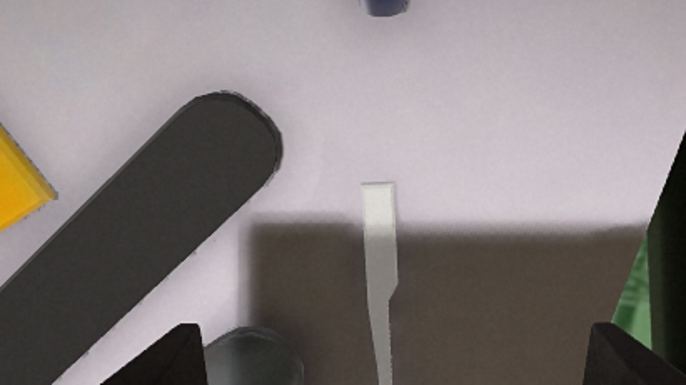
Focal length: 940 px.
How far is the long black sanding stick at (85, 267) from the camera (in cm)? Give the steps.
Actual size ≈ 2.1 cm
Endpoints: (53, 235), (130, 311)
Size in the image = √((130 − 53)² + (311 − 235)²) = 108 px
Distance from the camera = focal length × actual size / size in the image = 940 × 2.1 / 108 = 18.3 cm
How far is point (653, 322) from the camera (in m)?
0.464
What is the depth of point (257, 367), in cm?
18.9
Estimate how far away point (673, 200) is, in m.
0.409
